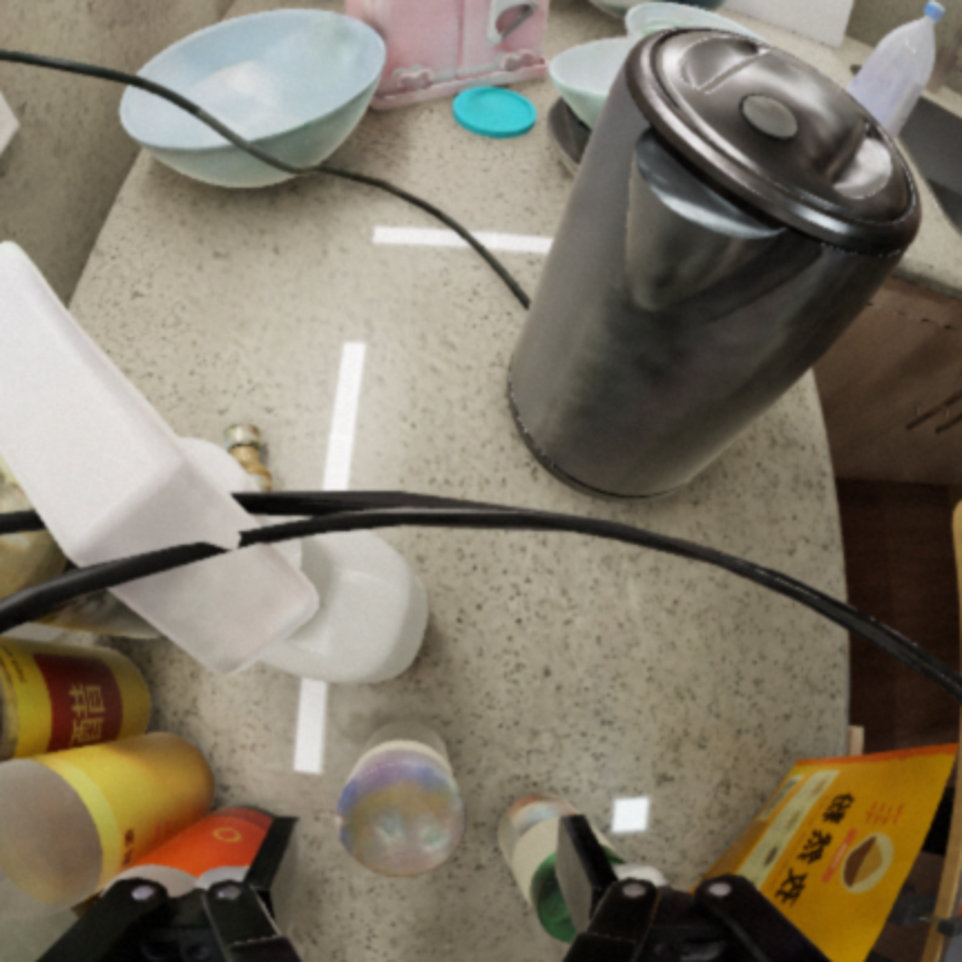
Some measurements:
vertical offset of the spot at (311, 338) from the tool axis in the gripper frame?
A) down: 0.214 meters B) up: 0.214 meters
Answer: B
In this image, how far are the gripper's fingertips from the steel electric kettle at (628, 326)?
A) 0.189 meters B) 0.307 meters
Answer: A
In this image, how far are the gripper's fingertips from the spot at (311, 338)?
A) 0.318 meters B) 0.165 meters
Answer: A
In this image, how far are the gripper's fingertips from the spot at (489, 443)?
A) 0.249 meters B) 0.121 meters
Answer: A
